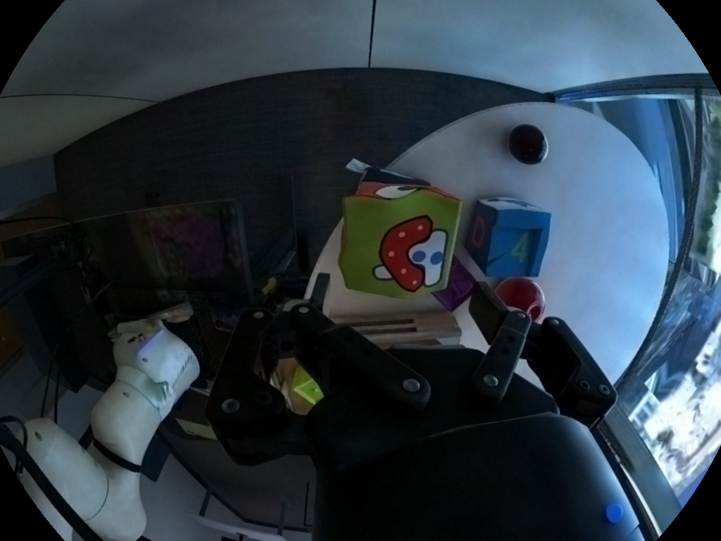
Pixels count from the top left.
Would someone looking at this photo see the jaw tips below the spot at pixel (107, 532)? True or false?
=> false
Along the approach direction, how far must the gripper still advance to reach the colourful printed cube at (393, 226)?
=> 0.032 m
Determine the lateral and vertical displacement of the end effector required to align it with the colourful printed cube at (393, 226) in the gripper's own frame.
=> 0.003 m to the left, 0.028 m up
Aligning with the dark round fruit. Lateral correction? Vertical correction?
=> 0.177 m to the right, 0.106 m up
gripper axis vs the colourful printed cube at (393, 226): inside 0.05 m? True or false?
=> true
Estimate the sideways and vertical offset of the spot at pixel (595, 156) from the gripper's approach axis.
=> 0.347 m to the right, 0.121 m up
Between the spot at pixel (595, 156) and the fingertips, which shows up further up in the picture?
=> the spot at pixel (595, 156)
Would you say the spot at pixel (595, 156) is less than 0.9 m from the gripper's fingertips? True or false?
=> true
